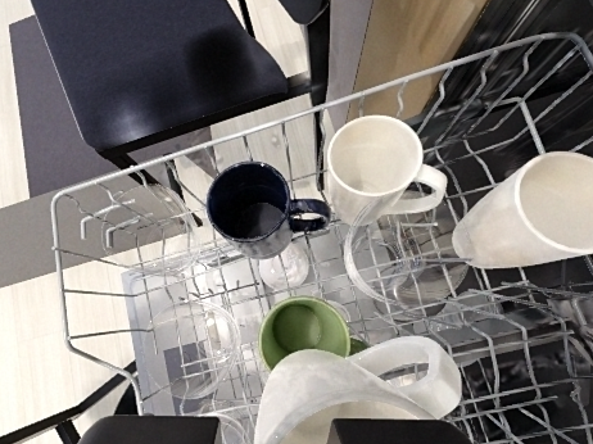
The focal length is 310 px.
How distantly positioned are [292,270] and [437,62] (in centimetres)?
40.2

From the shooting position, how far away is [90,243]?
3.307ft

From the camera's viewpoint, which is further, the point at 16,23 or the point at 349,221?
the point at 16,23

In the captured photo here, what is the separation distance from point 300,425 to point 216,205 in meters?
0.22

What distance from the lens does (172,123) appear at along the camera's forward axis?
0.53m

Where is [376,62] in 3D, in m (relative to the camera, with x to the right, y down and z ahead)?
(0.121, -0.255, 0.584)

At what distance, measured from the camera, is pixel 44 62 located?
4.030 ft

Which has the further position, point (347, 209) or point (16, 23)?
point (16, 23)

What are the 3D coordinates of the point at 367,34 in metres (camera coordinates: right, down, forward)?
(0.107, -0.304, 0.592)

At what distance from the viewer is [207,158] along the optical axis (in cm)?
109.3

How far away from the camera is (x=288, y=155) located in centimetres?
35.3

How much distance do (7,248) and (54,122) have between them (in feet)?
1.67

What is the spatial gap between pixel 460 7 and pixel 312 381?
1.272 ft

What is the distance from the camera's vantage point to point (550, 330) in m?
0.36

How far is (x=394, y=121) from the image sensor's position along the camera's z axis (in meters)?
0.32

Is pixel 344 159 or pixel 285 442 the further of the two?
pixel 344 159

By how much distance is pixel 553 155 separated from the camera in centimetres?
29.6
